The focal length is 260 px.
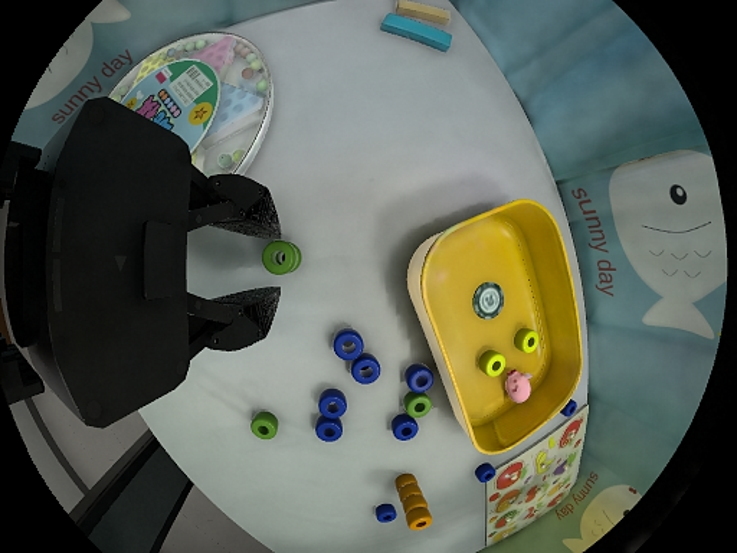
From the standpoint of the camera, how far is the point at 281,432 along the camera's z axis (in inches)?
9.55

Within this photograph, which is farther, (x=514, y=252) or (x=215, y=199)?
(x=514, y=252)

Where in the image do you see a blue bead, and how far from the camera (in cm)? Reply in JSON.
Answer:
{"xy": [338, 340], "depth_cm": 22.7}

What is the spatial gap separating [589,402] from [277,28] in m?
0.79

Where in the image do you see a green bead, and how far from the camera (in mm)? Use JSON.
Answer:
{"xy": [271, 425], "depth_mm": 222}

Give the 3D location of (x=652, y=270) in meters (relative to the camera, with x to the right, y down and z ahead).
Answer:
(0.330, -0.008, 0.178)

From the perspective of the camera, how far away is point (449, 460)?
0.28 metres

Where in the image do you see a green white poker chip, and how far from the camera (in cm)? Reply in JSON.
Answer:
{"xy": [484, 301], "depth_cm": 26.1}

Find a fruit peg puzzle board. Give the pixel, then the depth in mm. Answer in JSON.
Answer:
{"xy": [491, 503], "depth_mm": 287}

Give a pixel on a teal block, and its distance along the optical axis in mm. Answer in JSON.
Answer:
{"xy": [436, 36], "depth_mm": 233}

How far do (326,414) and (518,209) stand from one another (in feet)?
0.91

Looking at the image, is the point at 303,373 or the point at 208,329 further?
the point at 303,373

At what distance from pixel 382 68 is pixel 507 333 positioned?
0.34m

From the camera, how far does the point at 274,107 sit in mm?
226

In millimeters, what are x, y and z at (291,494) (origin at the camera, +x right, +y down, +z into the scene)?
(-99, 279, 247)

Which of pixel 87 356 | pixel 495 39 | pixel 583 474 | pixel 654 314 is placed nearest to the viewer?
pixel 87 356

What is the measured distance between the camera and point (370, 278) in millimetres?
249

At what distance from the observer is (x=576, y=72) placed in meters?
0.17

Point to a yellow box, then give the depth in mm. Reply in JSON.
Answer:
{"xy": [533, 300], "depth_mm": 276}

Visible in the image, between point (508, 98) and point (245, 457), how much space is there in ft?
1.85

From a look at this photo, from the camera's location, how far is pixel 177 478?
1.114 ft

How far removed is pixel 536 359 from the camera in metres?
0.28

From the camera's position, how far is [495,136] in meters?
0.26
